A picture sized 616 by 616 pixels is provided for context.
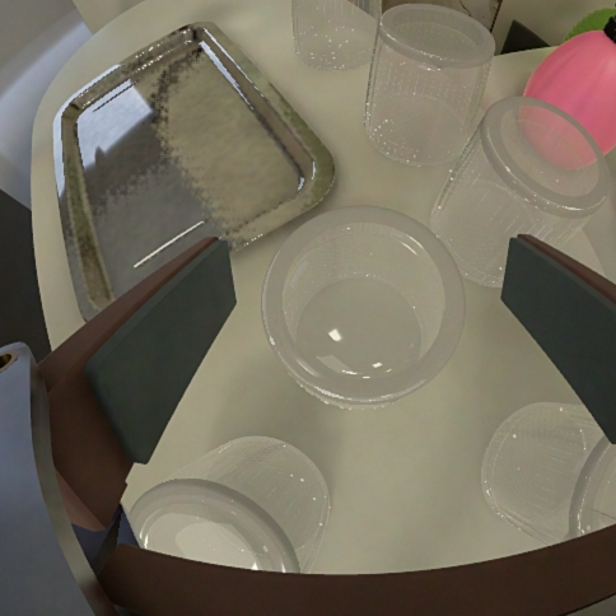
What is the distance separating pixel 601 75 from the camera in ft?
0.448

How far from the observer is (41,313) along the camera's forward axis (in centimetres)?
39.8

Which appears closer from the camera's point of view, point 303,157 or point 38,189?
point 303,157

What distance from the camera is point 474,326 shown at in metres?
0.193

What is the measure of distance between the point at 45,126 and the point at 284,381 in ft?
1.368

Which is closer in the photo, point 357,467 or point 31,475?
point 31,475

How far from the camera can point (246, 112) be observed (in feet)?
0.823

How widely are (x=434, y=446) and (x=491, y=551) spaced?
8.6cm

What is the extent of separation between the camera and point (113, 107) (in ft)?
0.925

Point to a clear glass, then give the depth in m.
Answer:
[362, 287], 0.114 m

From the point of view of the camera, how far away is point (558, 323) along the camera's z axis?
6.0 cm

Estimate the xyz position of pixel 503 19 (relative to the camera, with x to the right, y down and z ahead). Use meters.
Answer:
(0.325, -0.517, 0.395)

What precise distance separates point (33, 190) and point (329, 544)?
409mm

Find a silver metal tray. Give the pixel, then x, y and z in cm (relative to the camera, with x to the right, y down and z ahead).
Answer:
[190,133], at (-10.0, -14.3, 25.3)

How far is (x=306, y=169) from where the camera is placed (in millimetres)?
224

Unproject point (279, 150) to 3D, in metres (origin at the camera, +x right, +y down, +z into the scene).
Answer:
(-0.023, -0.114, 0.237)

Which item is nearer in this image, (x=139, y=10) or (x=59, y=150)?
(x=59, y=150)

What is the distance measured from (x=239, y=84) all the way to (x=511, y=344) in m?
0.293

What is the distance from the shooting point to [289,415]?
0.195 meters
